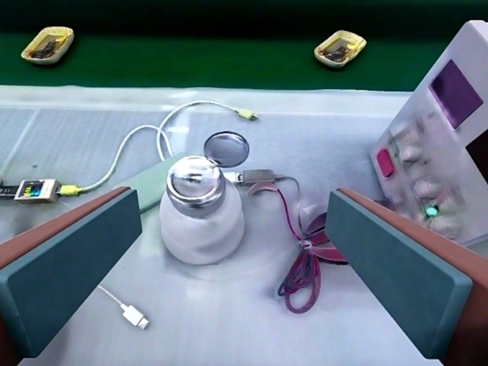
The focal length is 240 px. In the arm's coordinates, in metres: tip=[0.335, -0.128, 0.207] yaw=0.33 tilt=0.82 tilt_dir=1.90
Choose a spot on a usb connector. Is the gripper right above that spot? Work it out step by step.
Usb connector: at (245, 179)
Where the gripper would land: (234, 270)
Gap right in the picture ≈ 0.012 m
Gap up in the picture ≈ 0.104 m
Picture right, in the arm's axes = (cos(yaw), sin(yaw)) = (cos(0.33), sin(0.33)) = (0.946, 0.324)
Picture up, in the arm's axes = (-sin(yaw), cos(yaw)) = (-0.324, 0.946)
Move = gap right × picture right + gap up × picture up = 0.012 × (0.946, 0.324) + 0.104 × (-0.324, 0.946) = (-0.022, 0.102) m
Target = tip + move = (0.335, -0.128) + (-0.022, 0.102) = (0.313, -0.026) m
Length of the move = √((-0.022)² + 0.102²) = 0.104 m
Lined up (within 0.02 m)? 0.104 ≥ 0.02, so no
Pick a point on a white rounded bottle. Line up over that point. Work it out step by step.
White rounded bottle: at (199, 233)
Where the gripper would land: (234, 270)
Gap right in the picture ≈ -0.029 m
Gap up in the picture ≈ 0.017 m
Picture right, in the arm's axes = (cos(yaw), sin(yaw)) = (cos(0.33), sin(0.33)) = (0.946, 0.324)
Picture up, in the arm's axes = (-sin(yaw), cos(yaw)) = (-0.324, 0.946)
Move = gap right × picture right + gap up × picture up = -0.029 × (0.946, 0.324) + 0.017 × (-0.324, 0.946) = (-0.033, 0.007) m
Target = tip + move = (0.335, -0.128) + (-0.033, 0.007) = (0.302, -0.121) m
Length of the move = √((-0.033)² + 0.007²) = 0.034 m
Already lined up (within 0.02 m)? 0.034 ≥ 0.02, so no
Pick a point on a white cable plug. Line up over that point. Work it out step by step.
White cable plug: at (132, 312)
Where the gripper would land: (234, 270)
Gap right in the picture ≈ -0.094 m
Gap up in the picture ≈ -0.039 m
Picture right, in the arm's axes = (cos(yaw), sin(yaw)) = (cos(0.33), sin(0.33)) = (0.946, 0.324)
Picture up, in the arm's axes = (-sin(yaw), cos(yaw)) = (-0.324, 0.946)
Move = gap right × picture right + gap up × picture up = -0.094 × (0.946, 0.324) + (-0.039) × (-0.324, 0.946) = (-0.076, -0.067) m
Target = tip + move = (0.335, -0.128) + (-0.076, -0.067) = (0.259, -0.195) m
Length of the move = √((-0.076)² + (-0.067)²) = 0.101 m
Already lined up (within 0.02 m)? 0.101 ≥ 0.02, so no
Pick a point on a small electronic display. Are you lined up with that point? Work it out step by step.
Small electronic display: at (39, 195)
Where the gripper would land: (234, 270)
Gap right in the picture ≈ -0.218 m
Gap up in the picture ≈ 0.081 m
Picture right, in the arm's axes = (cos(yaw), sin(yaw)) = (cos(0.33), sin(0.33)) = (0.946, 0.324)
Picture up, in the arm's axes = (-sin(yaw), cos(yaw)) = (-0.324, 0.946)
Move = gap right × picture right + gap up × picture up = -0.218 × (0.946, 0.324) + 0.081 × (-0.324, 0.946) = (-0.232, 0.006) m
Target = tip + move = (0.335, -0.128) + (-0.232, 0.006) = (0.103, -0.122) m
Length of the move = √((-0.232)² + 0.006²) = 0.232 m
Lined up (within 0.02 m)? 0.232 ≥ 0.02, so no
